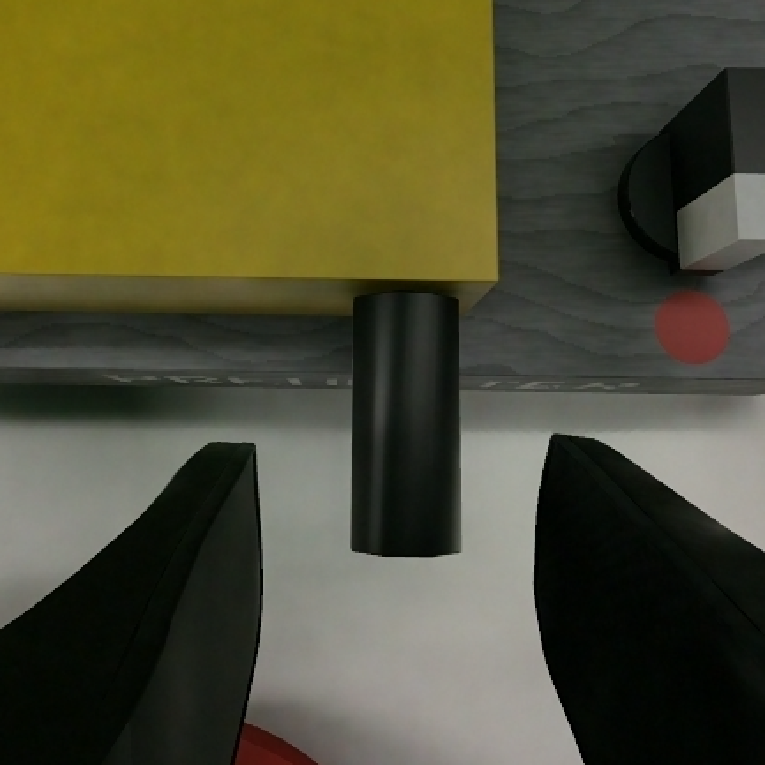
the grey box station at [568, 7] fingertip range (inches): 4.0
the spot at pixel [509, 456] left-right offset relative to the gripper (inches): right 1.2
the spot at pixel [68, 6] approach depth from the jaw tips (inches): 1.5
jaw tip to the spot at pixel [387, 568] distance (inches): 3.2
lateral correction for the spot at pixel [68, 6] (inches): left 1.8
